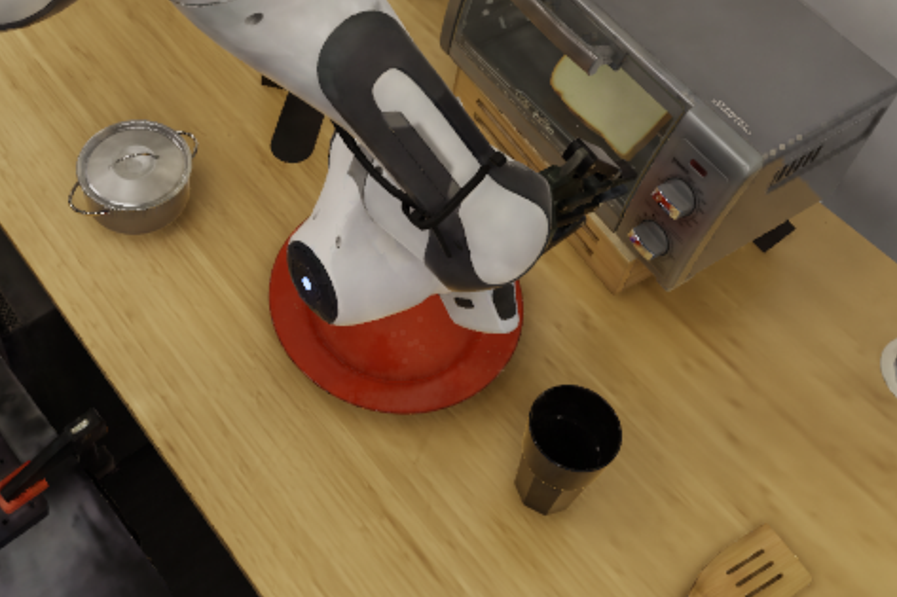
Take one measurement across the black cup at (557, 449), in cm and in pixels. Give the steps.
Actual size ≈ 7.5 cm
Endpoints: (521, 440), (610, 462)
Size in the image = sqrt((610 - 521)^2 + (462 - 440)^2) = 92 px
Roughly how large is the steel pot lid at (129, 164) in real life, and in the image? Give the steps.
Actual size ≈ 12.0 cm
Endpoints: (78, 164), (191, 164)
Size in the image = 191 - 78 = 113 px
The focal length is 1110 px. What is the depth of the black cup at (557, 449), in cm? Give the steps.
Distance = focal length * actual size / size in the image = 1110 * 7.5 / 92 = 90.5 cm
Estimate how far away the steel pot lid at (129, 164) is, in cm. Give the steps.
Distance = focal length * actual size / size in the image = 1110 * 12.0 / 113 = 117.9 cm
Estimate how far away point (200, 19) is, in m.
0.64
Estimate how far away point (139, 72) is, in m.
1.33
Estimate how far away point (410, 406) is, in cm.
104.3
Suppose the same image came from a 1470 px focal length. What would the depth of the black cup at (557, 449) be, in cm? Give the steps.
Distance = focal length * actual size / size in the image = 1470 * 7.5 / 92 = 119.8 cm
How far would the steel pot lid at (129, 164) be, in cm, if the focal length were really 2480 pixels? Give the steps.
Distance = focal length * actual size / size in the image = 2480 * 12.0 / 113 = 263.4 cm
